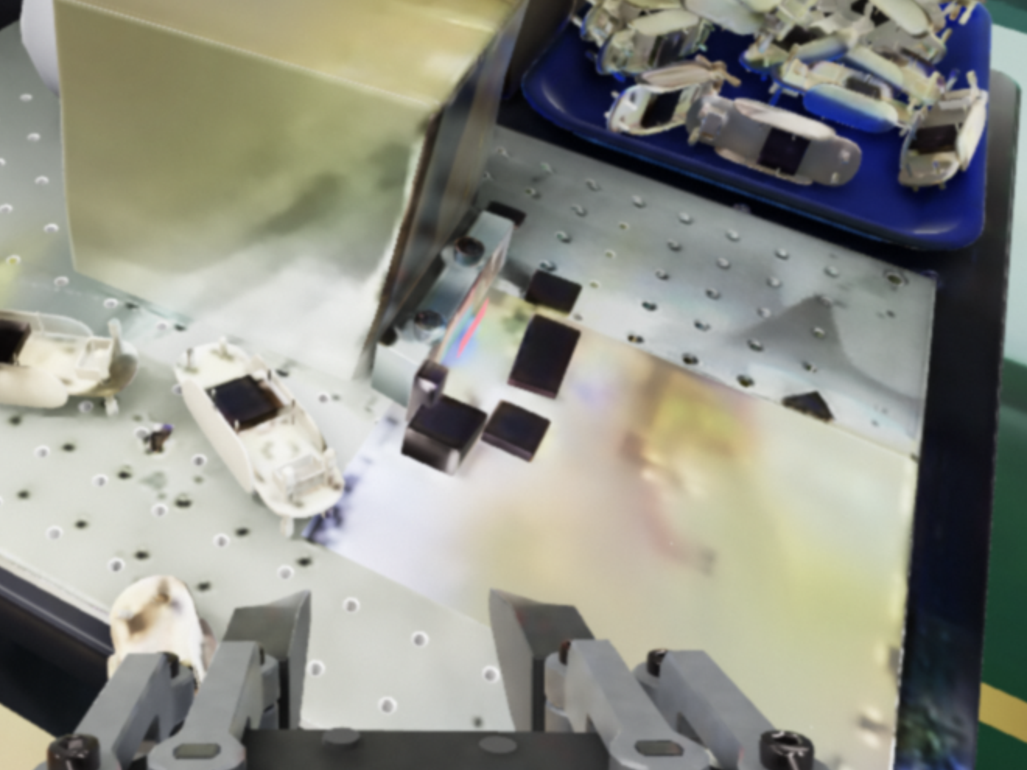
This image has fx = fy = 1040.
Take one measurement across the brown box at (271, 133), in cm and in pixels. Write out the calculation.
True size ≈ 17.2 cm
Edge pixels: (57, 71), (478, 193)
Size in the image = √((478 − 57)² + (193 − 71)²) = 438 px
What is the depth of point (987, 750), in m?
1.11
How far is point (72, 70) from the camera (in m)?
0.38
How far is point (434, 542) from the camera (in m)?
0.36
